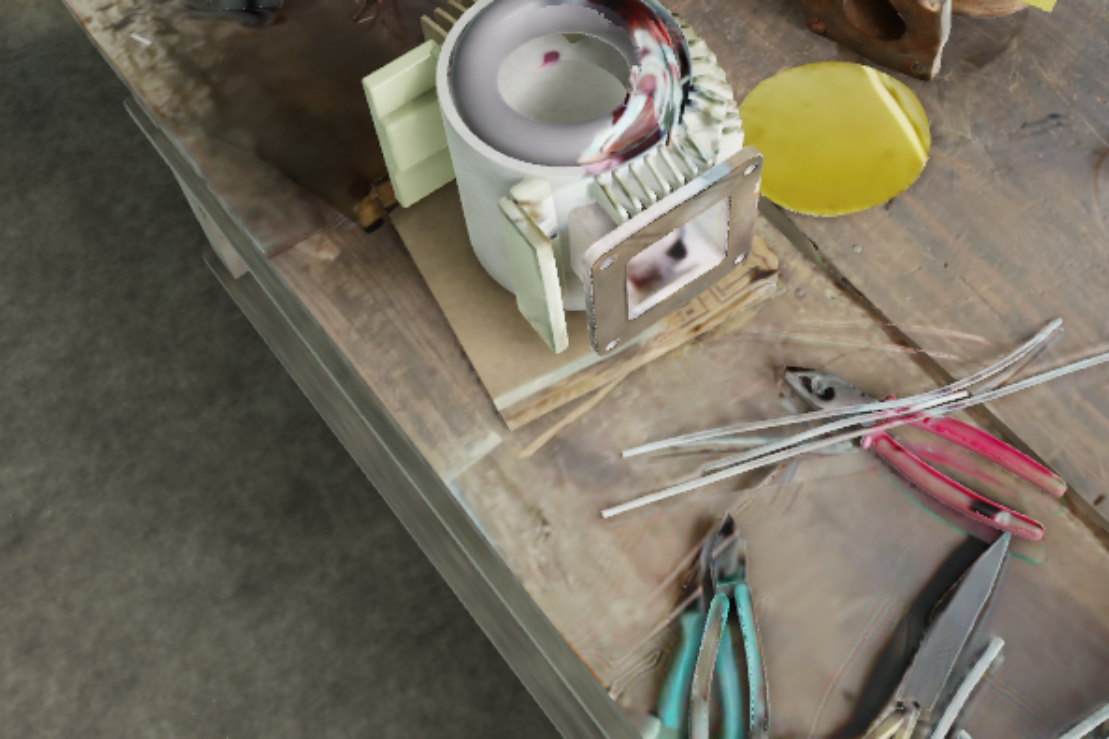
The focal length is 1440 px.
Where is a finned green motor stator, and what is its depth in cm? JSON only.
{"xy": [653, 156], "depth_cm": 99.7}
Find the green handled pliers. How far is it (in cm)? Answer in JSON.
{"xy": [734, 584], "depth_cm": 102.8}
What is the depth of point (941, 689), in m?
0.992
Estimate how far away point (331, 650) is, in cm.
198.5
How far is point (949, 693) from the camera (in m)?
0.995
